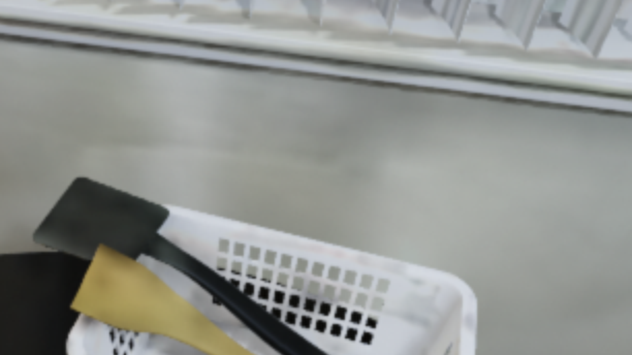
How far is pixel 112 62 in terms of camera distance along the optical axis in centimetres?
94.5

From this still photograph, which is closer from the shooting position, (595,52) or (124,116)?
(595,52)

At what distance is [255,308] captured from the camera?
0.648 meters

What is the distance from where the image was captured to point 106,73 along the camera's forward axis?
37.57 inches

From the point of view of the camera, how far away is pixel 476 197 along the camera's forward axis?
41.77 inches

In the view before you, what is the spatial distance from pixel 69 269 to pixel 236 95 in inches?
13.31

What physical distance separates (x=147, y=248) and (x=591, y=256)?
0.722 meters

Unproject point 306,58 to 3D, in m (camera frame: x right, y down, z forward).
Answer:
(-0.013, -0.140, 0.914)

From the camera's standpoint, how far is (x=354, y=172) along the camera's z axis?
1041 millimetres

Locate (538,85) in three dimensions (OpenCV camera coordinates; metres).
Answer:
(0.250, -0.104, 0.931)

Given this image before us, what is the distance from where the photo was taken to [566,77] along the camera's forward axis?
0.906 metres

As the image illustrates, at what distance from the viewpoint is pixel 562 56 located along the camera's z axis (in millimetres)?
932

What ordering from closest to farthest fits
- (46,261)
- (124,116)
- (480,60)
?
(46,261) → (480,60) → (124,116)

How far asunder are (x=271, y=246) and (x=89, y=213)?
0.157 m

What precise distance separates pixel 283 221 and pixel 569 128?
387mm

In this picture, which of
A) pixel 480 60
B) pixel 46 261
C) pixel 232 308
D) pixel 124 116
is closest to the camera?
pixel 232 308

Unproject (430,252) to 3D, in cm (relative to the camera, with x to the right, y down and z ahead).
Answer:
(16.1, 10.9, 112.7)

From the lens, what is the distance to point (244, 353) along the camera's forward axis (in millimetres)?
600

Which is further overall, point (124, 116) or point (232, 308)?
point (124, 116)

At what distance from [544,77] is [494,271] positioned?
0.343m

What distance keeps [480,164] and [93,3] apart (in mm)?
527

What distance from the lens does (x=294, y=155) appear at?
3.370 ft
